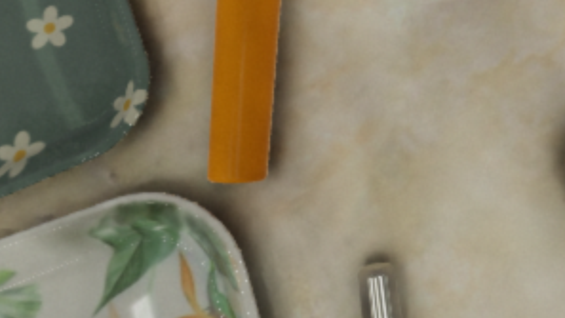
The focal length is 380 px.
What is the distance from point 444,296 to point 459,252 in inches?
0.95

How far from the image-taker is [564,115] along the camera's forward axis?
0.599ft

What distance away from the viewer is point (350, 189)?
0.720ft

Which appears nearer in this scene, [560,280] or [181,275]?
[560,280]

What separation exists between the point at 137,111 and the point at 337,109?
106 millimetres

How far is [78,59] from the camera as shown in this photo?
0.861ft

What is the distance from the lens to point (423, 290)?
0.681 feet

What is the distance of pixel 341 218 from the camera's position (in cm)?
22.1

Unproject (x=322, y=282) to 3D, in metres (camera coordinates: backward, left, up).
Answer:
(-0.224, -0.027, -0.065)

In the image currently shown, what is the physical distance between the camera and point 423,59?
20.7cm

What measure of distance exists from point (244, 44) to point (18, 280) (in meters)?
0.175

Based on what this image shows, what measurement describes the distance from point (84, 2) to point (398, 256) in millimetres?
239

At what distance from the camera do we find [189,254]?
241 millimetres

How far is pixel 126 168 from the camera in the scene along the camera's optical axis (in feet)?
0.845

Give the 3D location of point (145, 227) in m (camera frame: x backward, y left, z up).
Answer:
(-0.243, 0.065, -0.032)

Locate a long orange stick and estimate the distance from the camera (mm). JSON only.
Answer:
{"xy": [246, 128], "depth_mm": 207}
